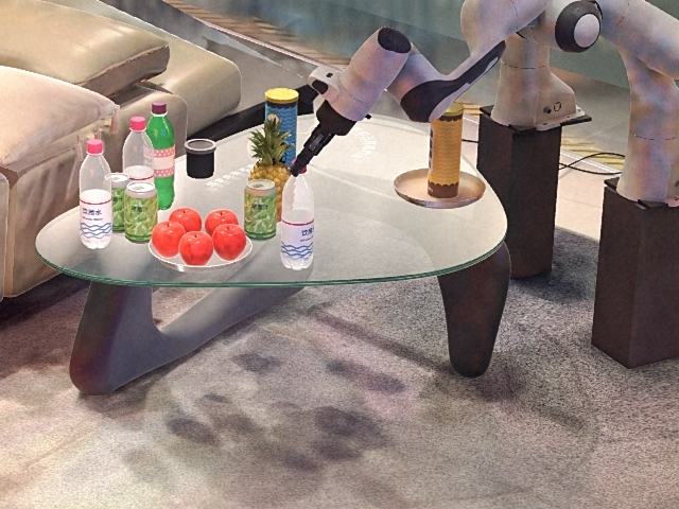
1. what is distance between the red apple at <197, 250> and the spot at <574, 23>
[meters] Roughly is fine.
0.9 m
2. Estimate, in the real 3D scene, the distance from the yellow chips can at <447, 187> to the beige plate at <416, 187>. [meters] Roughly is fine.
0.1 m
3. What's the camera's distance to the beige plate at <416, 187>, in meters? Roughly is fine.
4.8 m
